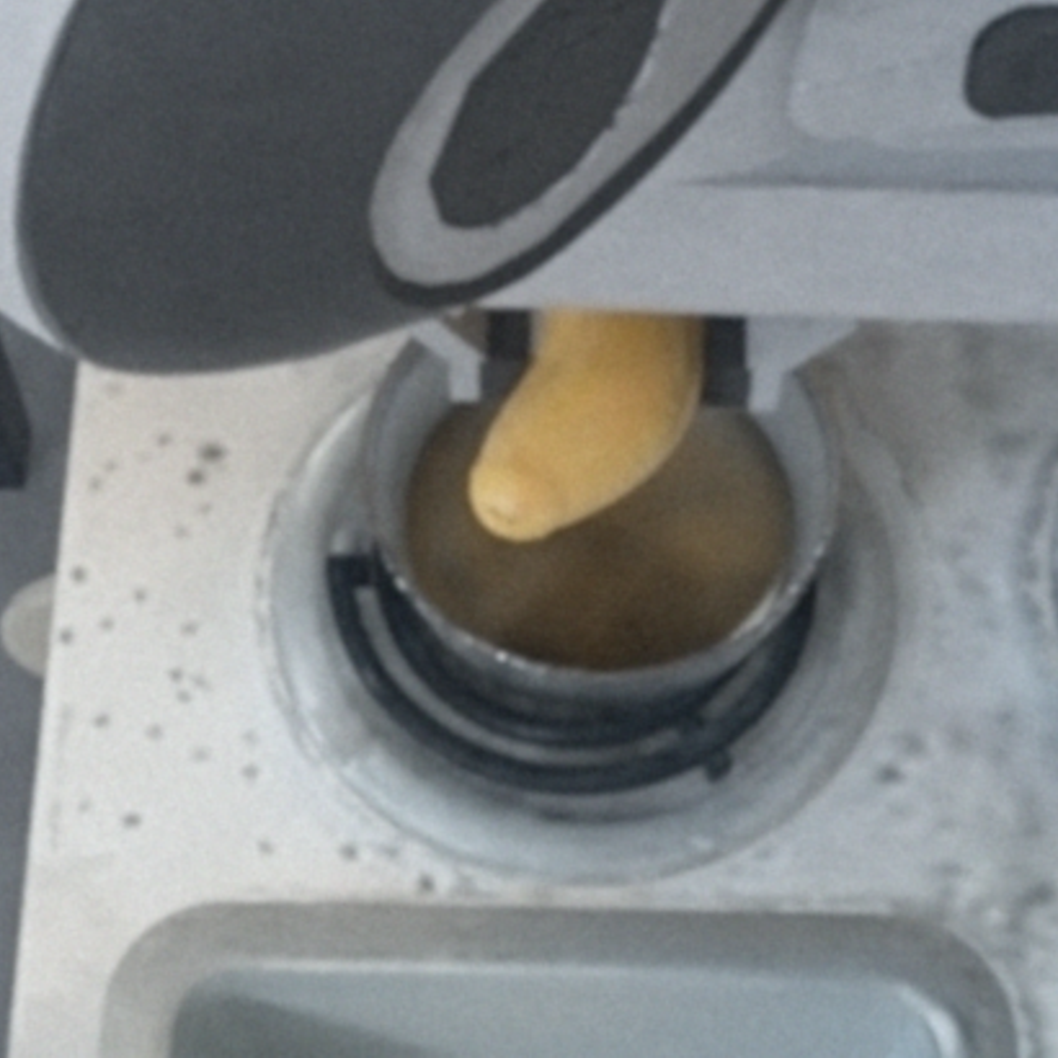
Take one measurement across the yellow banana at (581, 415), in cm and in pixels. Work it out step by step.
Real size ≈ 2.9 cm
Edge pixels: (518, 388), (668, 454)
Size in pixels = √((668 − 518)² + (454 − 388)²) = 164 px
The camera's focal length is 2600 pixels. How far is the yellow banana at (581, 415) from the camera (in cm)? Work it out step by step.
Distance = focal length × real size ÷ size in pixels = 2600 × 2.9 ÷ 164 = 46.0 cm
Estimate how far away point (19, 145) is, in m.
0.22
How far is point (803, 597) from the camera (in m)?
0.53
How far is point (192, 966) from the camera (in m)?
0.51
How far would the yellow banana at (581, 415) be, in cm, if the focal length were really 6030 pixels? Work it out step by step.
Distance = focal length × real size ÷ size in pixels = 6030 × 2.9 ÷ 164 = 106.6 cm
